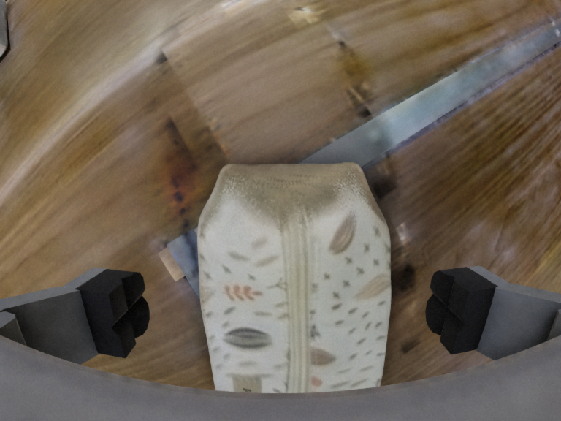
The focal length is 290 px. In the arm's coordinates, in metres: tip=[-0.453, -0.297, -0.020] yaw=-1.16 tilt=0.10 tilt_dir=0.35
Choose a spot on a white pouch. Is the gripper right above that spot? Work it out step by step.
White pouch: at (277, 305)
Spot straight below the gripper: (285, 263)
Error right in the image ≈ -0.003 m
Error up in the image ≈ -0.020 m
Image right, in the arm's axes = (cos(yaw), sin(yaw)) = (cos(-1.16), sin(-1.16)) = (0.399, -0.917)
Image up, in the arm's axes = (-sin(yaw), cos(yaw)) = (0.917, 0.399)
Move = error right × image right + error up × image up = -0.003 × (0.399, -0.917) + (-0.020) × (0.917, 0.399) = (-0.020, -0.005) m
Goal = tip + move = (-0.453, -0.297) + (-0.020, -0.005) = (-0.473, -0.302) m
Length of the move = √((-0.020)² + (-0.005)²) = 0.021 m
Lined up (within 0.02 m)? 0.021 ≥ 0.02, so no
